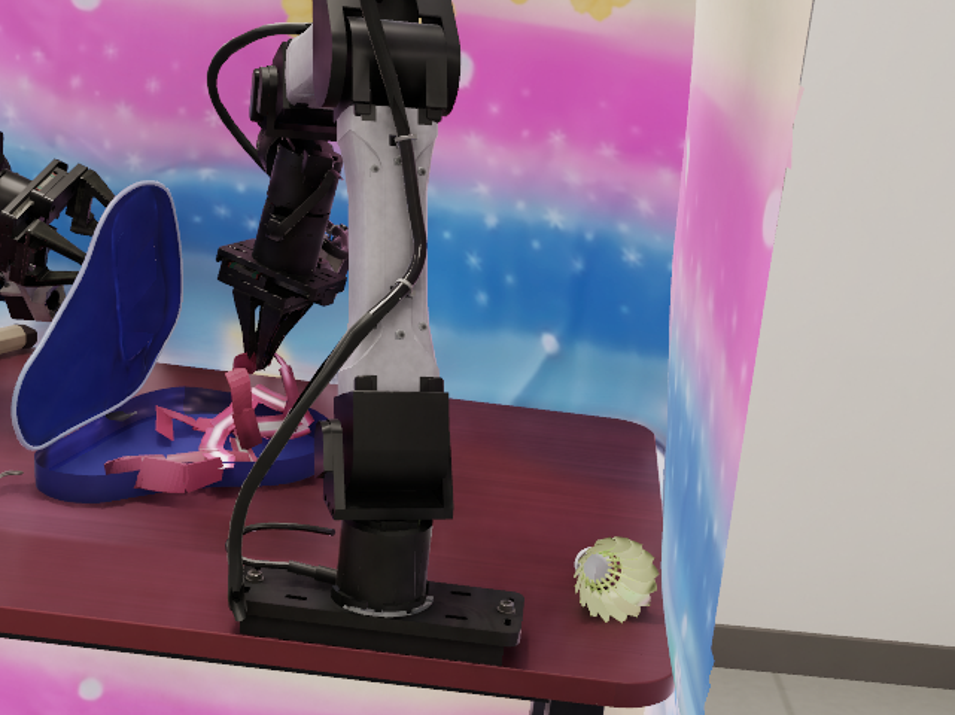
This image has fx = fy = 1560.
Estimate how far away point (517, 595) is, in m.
1.113
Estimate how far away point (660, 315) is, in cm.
160.0
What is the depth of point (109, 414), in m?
1.396
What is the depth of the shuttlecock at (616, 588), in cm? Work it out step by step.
Actual span ~ 6.1 cm
Edges: (616, 536), (616, 619)
Span in pixels = 619 - 536 = 83 px
Depth = focal length * actual span / span in pixels = 1560 * 6.1 / 83 = 114.7 cm
